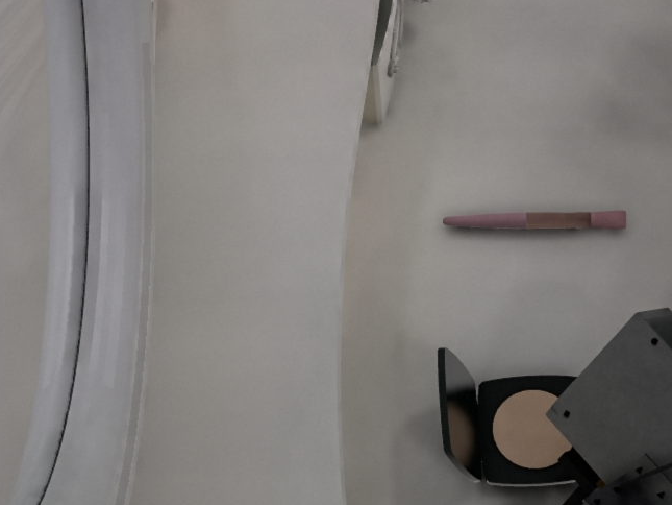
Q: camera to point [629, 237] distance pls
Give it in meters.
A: About 1.24 m
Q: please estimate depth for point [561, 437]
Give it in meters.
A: About 1.18 m
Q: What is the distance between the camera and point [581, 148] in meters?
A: About 1.27 m
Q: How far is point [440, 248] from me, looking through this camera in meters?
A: About 1.25 m
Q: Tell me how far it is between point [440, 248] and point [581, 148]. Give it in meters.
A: About 0.12 m
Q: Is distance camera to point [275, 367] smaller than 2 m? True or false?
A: True
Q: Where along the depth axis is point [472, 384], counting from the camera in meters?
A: About 1.19 m
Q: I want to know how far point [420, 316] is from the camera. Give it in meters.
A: About 1.23 m
